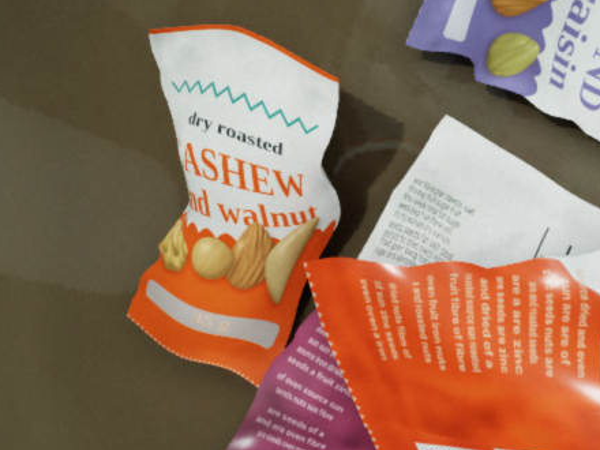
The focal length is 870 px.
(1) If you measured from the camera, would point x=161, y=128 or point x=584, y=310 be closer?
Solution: point x=584, y=310
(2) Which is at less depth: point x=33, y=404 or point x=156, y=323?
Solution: point x=156, y=323
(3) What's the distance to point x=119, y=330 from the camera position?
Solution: 31.8 cm
